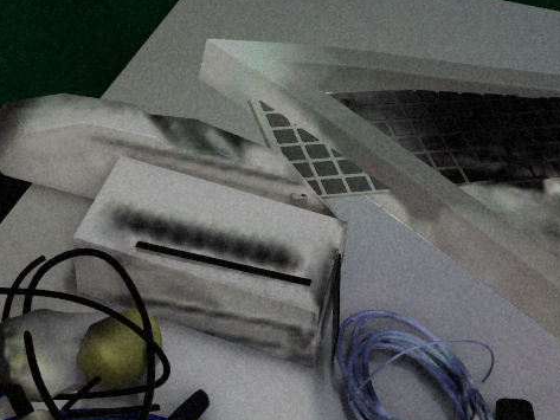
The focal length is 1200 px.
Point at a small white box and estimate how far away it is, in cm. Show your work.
Position in the image: (193, 245)
Endpoints: (83, 221), (339, 298)
Span in pixels = sqrt((339 - 83)**2 + (298 - 221)**2) = 267 px
Real span ~ 18.2 cm
Distance = focal length * real span / span in pixels = 1200 * 18.2 / 267 = 81.8 cm
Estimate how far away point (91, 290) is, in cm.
82.9
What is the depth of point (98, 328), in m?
0.749
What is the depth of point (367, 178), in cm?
88.1
